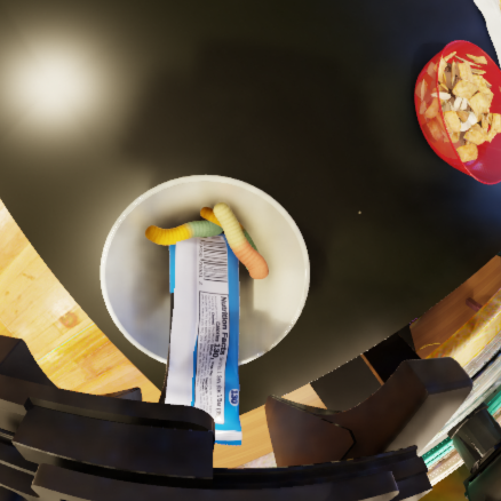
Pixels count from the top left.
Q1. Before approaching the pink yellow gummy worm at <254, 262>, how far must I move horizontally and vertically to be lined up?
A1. 31 mm right and 59 mm up.

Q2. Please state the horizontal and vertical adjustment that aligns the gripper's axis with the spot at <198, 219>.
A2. You'd go 5 mm left and 81 mm up.

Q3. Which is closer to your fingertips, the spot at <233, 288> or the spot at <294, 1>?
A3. The spot at <233, 288> is closer.

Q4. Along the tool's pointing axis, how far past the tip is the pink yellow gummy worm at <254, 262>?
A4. About 57 mm, forward only.

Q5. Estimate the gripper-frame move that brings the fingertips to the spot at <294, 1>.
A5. Shift 66 mm right, 257 mm up and 107 mm forward.

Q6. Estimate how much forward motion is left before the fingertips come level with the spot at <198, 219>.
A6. It's 82 mm.

